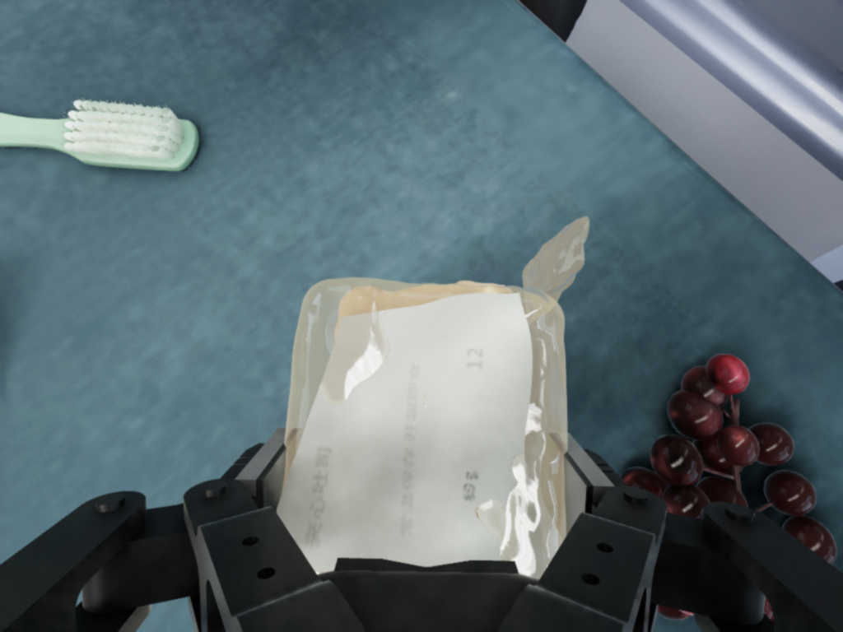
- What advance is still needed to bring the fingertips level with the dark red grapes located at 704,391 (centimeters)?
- 7.2 centimeters
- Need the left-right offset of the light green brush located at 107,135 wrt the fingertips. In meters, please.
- 0.178 meters to the left
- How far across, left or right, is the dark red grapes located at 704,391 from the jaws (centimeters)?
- 13.2 centimeters to the right
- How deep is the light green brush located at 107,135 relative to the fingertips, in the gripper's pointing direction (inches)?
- 5.3 inches
